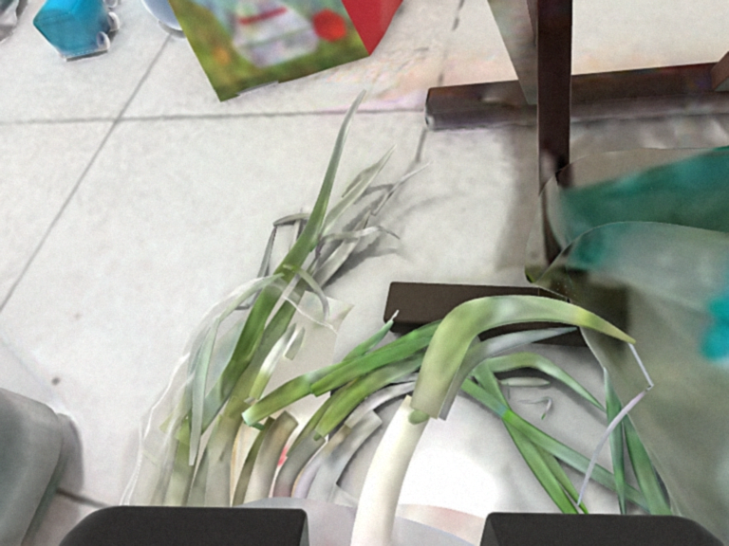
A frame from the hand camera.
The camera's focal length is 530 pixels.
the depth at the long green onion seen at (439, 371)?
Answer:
5.9 in or so.
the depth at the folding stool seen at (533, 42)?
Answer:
11.4 in or so.
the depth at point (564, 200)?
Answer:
12.2 in or so.
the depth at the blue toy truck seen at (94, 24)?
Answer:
29.2 in or so.
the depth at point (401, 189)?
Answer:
18.7 in or so.
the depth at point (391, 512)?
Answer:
5.9 in or so.
